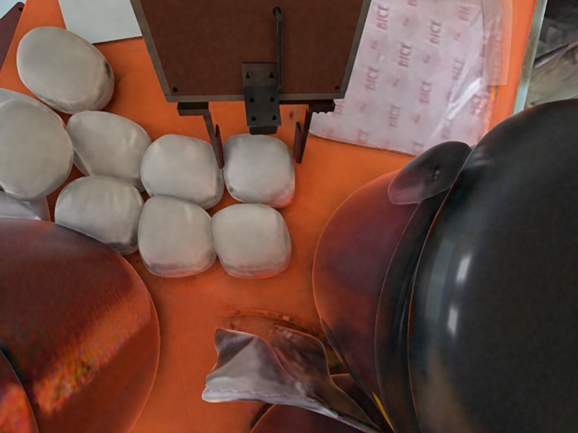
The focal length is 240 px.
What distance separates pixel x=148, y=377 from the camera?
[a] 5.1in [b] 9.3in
b
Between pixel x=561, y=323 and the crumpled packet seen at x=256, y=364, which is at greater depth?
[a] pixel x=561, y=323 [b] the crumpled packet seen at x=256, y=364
b
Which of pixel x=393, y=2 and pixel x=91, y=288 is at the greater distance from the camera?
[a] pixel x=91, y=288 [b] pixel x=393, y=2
b
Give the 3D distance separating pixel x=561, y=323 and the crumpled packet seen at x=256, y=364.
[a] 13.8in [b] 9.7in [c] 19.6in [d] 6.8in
d
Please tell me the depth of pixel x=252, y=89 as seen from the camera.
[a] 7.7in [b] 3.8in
a
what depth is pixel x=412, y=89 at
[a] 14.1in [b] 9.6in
a
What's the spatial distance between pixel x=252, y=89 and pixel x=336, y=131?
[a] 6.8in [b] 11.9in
a
